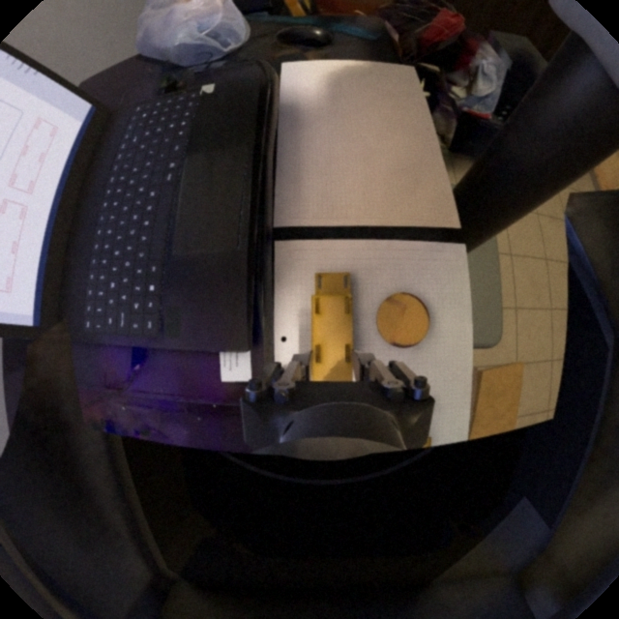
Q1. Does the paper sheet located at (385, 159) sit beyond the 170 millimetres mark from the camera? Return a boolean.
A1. true

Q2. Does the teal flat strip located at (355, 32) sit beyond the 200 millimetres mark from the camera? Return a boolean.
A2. true

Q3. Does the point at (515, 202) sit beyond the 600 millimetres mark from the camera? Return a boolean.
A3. false

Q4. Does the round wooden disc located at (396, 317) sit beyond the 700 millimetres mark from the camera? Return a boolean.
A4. false

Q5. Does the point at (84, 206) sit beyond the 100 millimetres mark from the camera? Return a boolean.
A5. true

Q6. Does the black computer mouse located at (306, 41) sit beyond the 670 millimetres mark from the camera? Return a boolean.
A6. false

